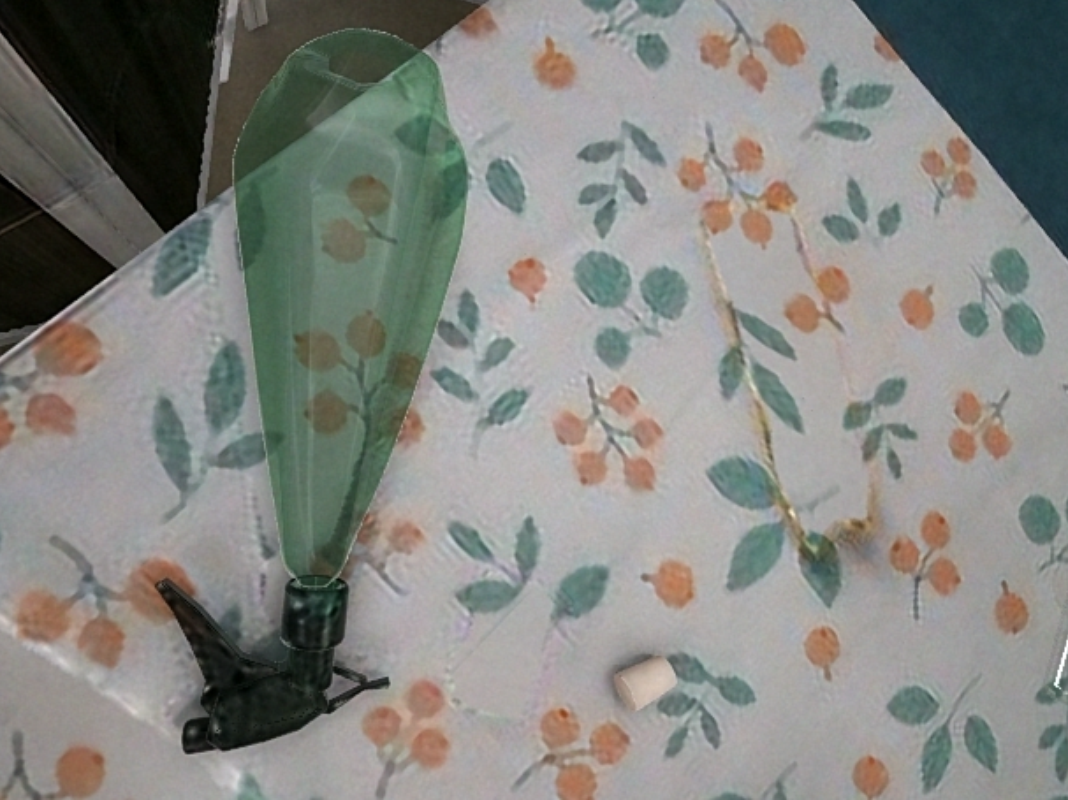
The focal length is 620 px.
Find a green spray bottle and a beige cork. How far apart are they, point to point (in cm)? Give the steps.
Green spray bottle: pixel (379, 210), depth ≈ 25.0 cm
Beige cork: pixel (658, 670), depth ≈ 32.0 cm
Difference across the image ≈ 25.6 cm
Depth difference = 32.0 - 25.0 = 7.0 cm
Straight-line distance = sqrt(difference across the image^2 + depth difference^2) = sqrt(25.6^2 + 7.0^2) = 26.5 cm
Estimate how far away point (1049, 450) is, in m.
0.403
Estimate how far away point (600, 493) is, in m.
0.342
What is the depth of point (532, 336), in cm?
34.4
